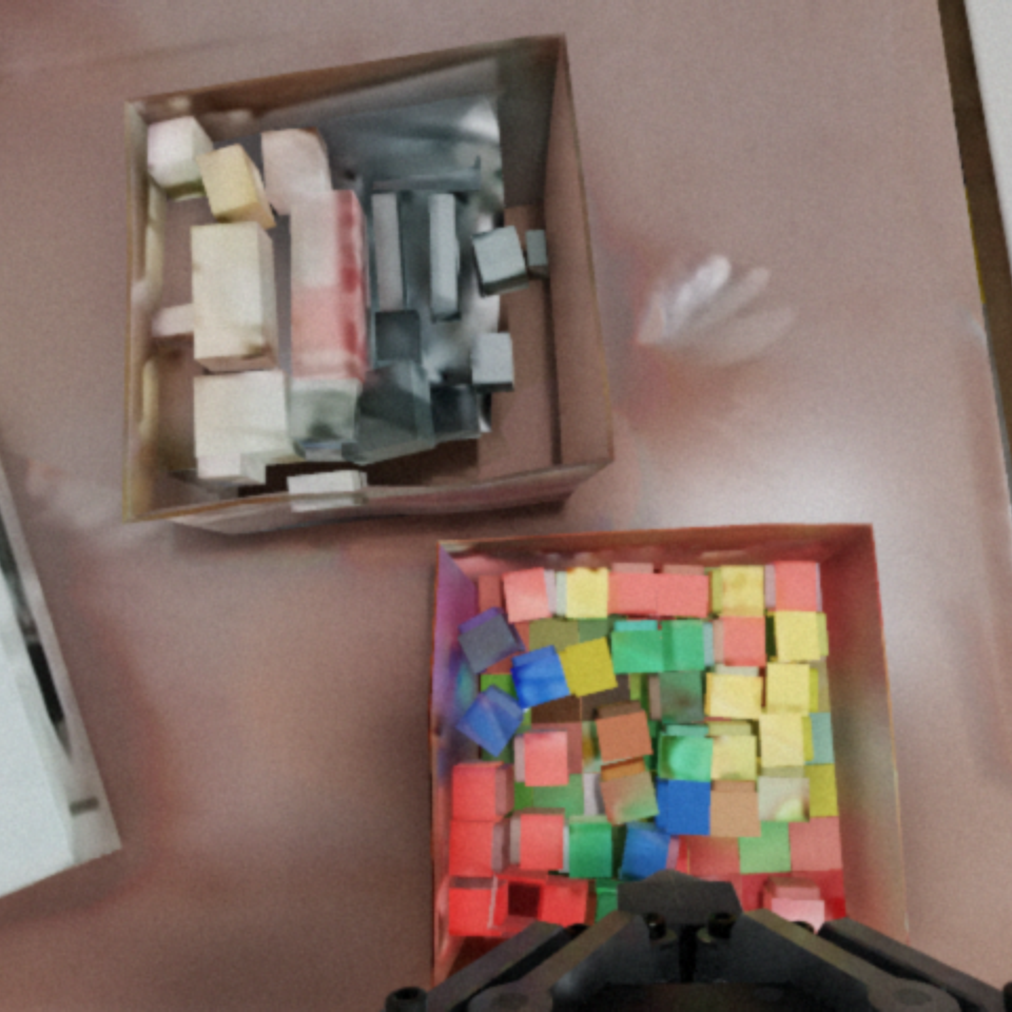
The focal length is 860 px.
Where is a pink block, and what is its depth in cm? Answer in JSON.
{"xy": [327, 232], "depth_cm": 24.2}
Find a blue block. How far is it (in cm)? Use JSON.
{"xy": [545, 663], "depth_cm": 25.6}
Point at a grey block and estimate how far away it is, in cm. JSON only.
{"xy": [494, 254], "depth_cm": 25.3}
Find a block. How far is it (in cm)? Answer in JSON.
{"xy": [582, 831], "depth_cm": 24.9}
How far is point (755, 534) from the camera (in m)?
0.260
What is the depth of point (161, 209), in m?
0.257
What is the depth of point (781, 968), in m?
0.131
